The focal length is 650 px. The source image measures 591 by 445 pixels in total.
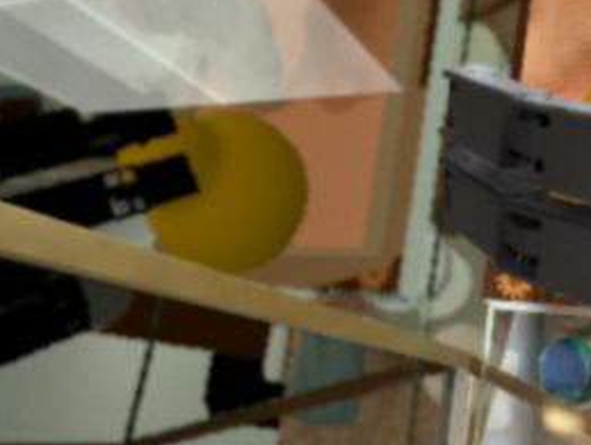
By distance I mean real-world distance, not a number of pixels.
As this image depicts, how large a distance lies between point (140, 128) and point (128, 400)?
79 mm

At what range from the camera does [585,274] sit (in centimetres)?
14.6

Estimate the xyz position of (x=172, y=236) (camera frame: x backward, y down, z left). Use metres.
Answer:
(-0.216, 0.005, 0.035)

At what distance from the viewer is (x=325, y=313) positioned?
0.879 feet

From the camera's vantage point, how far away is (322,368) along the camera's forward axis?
0.926 ft

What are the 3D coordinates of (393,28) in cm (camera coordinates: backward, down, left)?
(-33.0, -9.8, -5.2)

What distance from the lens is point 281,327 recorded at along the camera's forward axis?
259mm

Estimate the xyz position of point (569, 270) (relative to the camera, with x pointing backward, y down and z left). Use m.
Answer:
(-0.149, 0.012, -0.068)

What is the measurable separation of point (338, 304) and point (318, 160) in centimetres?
6.5

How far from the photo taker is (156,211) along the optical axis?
0.691 ft

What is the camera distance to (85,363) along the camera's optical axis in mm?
192

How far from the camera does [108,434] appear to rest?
19.8cm

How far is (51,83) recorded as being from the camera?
0.605ft

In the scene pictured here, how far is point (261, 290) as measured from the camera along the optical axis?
0.775ft
